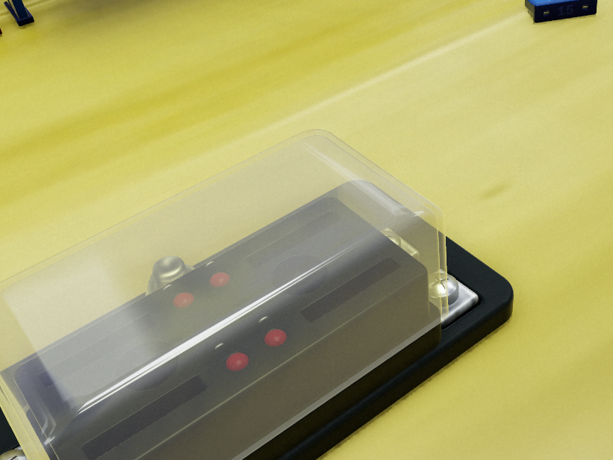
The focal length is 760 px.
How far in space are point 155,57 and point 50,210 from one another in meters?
0.07

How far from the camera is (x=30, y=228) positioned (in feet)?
0.60

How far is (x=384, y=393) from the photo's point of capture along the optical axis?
0.415ft

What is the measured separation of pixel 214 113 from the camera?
0.687 ft

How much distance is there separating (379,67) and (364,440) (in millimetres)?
123

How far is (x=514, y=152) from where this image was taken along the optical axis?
7.05 inches

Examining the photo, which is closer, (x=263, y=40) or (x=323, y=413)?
(x=323, y=413)

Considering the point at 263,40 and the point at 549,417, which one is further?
the point at 263,40

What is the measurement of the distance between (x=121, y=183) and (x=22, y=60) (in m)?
0.08

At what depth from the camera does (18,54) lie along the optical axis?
0.824 feet

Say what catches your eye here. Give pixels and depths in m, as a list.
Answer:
- blue fuse [556,4]: 0.222 m
- clear box [254,313]: 0.101 m

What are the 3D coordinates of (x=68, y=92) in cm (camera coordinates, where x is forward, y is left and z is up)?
(22.8, 6.9, 4.0)

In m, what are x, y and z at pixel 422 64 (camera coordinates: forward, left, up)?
(0.215, -0.033, 0.047)

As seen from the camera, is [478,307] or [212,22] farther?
[212,22]

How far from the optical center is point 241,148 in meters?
0.20

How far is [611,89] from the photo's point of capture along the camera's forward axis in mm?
194

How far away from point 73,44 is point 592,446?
20.3cm

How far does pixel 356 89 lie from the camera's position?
0.21 meters
